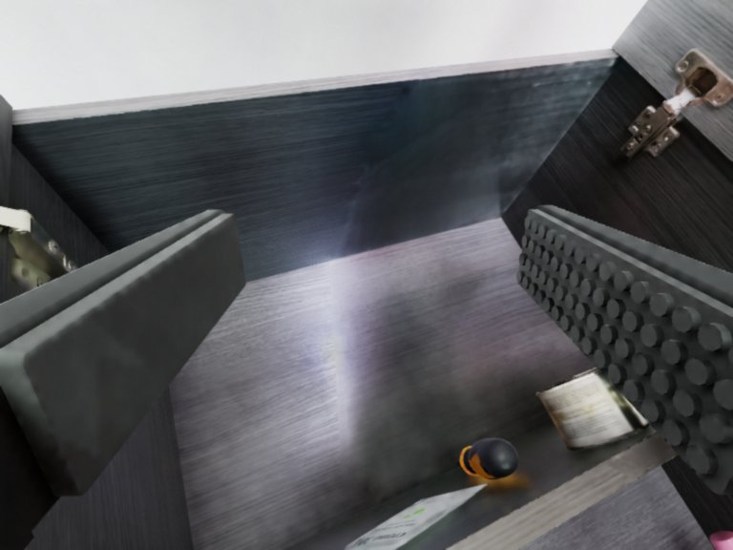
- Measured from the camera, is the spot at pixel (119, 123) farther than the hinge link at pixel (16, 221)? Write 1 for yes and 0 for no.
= 1
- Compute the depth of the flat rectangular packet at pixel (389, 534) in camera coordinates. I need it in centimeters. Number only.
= 24.9
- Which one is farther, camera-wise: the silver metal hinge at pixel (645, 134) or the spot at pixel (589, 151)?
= spot at pixel (589, 151)
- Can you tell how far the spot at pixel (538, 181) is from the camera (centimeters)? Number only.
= 56.1
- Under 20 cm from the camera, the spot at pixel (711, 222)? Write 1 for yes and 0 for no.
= 0
